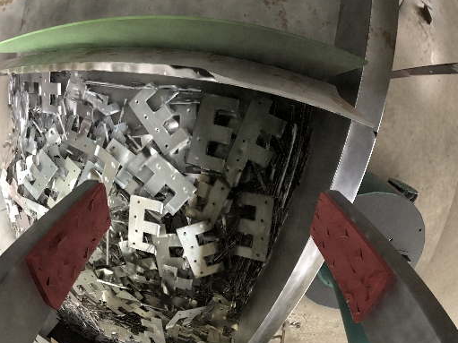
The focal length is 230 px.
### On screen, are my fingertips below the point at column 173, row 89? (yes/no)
Yes.

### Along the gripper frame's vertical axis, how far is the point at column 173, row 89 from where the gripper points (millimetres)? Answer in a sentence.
Shift 40 millimeters up.

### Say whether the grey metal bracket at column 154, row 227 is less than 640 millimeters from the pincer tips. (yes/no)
yes

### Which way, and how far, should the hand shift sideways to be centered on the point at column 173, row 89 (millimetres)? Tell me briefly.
Roughly 54 millimeters left.

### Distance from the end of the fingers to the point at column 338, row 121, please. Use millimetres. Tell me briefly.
Close to 191 millimeters.

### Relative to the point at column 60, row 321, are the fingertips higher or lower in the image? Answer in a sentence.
The fingertips are higher in the image.

